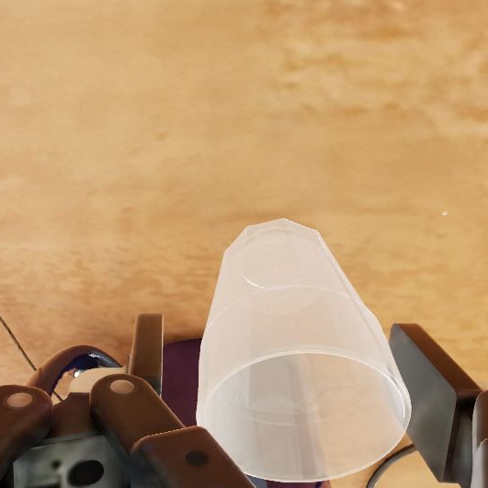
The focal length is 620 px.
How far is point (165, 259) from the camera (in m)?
0.205
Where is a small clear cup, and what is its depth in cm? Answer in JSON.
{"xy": [286, 322], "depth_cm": 14.3}
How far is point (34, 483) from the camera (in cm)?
11.0
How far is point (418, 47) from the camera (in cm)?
16.0
